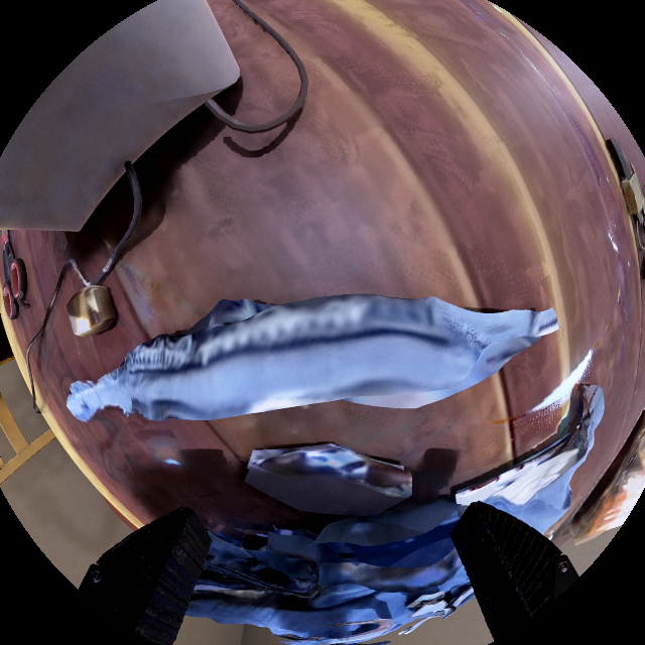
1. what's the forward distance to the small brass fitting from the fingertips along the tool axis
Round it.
0.01 m.
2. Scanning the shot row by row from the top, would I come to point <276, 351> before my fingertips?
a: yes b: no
a
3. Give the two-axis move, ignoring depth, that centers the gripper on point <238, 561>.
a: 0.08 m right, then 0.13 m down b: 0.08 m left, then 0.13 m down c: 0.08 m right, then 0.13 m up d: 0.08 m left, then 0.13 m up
b
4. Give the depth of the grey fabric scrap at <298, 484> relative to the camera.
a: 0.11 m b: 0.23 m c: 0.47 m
a
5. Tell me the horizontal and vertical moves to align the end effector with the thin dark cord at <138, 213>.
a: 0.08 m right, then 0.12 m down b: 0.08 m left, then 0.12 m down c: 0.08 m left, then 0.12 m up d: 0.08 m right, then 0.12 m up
c
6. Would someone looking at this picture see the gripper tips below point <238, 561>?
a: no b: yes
a
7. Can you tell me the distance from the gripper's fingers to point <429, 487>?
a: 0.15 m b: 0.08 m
b
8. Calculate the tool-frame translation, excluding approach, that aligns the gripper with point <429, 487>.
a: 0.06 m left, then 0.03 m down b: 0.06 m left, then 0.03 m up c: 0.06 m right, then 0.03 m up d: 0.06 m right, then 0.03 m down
d
